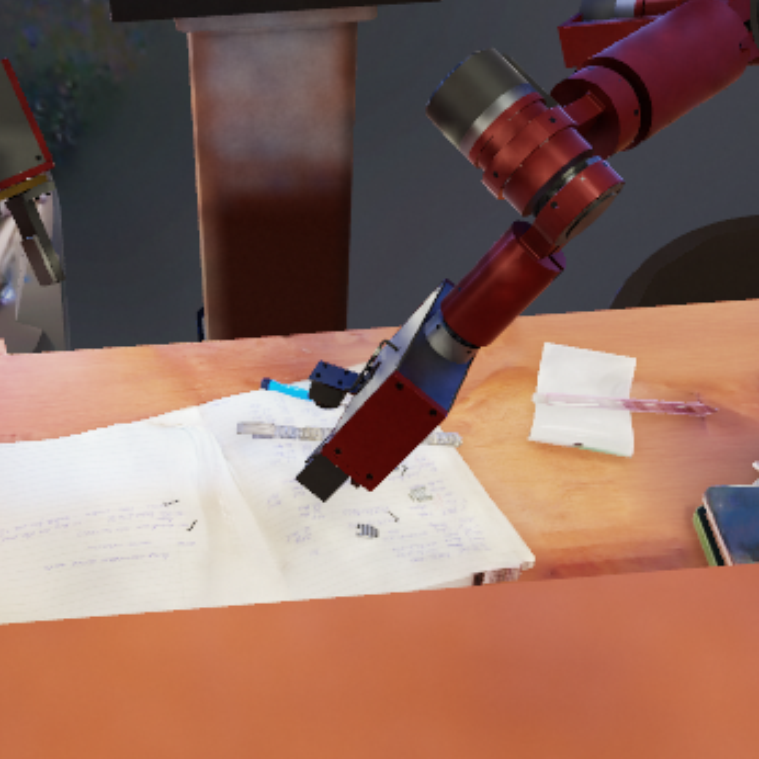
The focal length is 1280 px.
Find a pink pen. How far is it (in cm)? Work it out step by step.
Location: (643, 406)
Edges: (533, 397), (719, 411)
Apparent size = √((719 - 533)² + (411 - 397)²) = 187 px
Real size ≈ 14.9 cm
Depth = focal length × real size / apparent size = 1280 × 14.9 / 187 = 102.0 cm
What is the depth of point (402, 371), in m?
0.799
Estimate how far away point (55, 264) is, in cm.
92.5
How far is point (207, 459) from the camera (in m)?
1.001
